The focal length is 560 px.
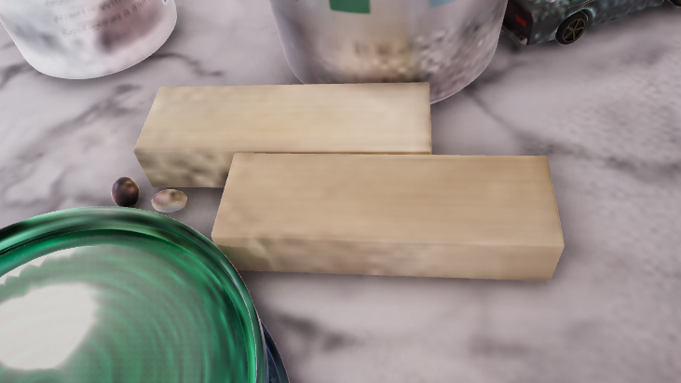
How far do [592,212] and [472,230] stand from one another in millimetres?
38

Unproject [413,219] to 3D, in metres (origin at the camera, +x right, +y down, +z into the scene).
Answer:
(0.016, 0.006, 0.121)

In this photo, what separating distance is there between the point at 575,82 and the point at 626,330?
79 millimetres

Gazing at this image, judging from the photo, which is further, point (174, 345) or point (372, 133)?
point (372, 133)

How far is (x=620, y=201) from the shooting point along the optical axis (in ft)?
0.451

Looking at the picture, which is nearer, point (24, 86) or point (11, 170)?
point (11, 170)

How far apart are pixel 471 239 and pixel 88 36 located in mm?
132

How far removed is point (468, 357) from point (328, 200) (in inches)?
1.77

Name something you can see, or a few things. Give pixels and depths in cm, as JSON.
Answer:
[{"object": "wooden block", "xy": [368, 226], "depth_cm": 12.1}, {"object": "dark brown ball", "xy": [126, 188], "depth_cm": 14.9}]

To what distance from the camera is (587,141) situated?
0.151 metres

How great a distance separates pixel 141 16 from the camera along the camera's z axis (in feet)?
0.587

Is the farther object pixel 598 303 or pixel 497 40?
pixel 497 40

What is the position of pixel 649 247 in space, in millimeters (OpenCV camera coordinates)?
(72, 13, 129)

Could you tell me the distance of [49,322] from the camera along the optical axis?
0.399 ft

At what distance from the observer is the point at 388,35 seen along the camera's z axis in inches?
5.40

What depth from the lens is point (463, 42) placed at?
14.6 centimetres

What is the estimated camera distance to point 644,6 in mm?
179

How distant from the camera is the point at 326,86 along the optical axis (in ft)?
0.496
